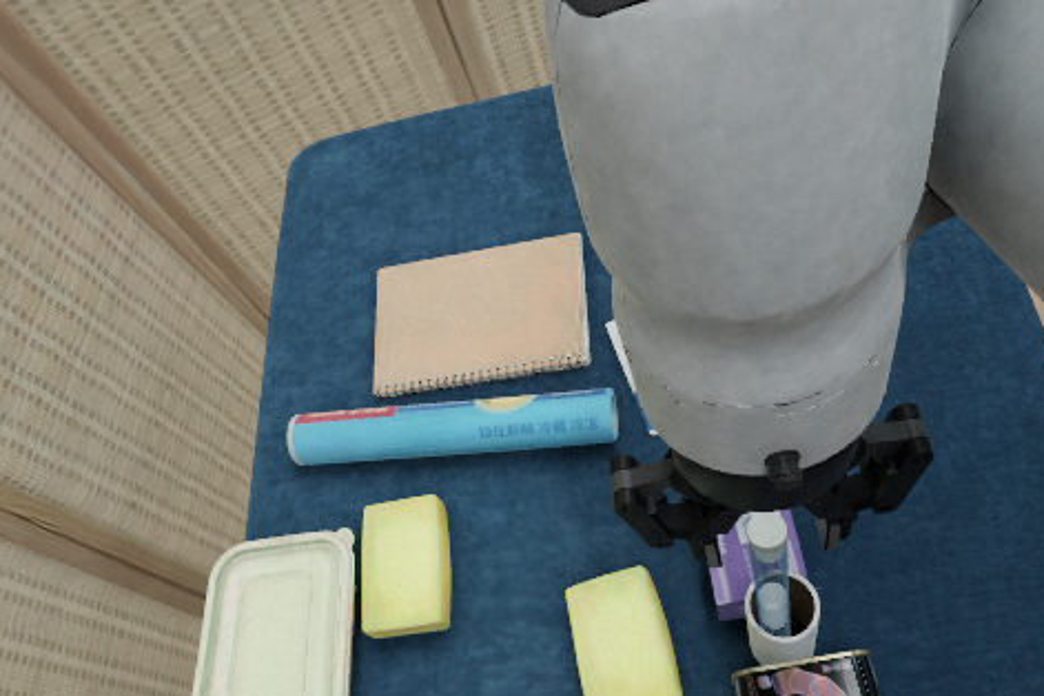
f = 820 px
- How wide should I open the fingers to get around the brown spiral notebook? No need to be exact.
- 8 inches.
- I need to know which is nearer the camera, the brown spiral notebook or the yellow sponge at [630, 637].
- The yellow sponge.
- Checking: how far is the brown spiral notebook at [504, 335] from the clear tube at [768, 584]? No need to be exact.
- 15 inches.
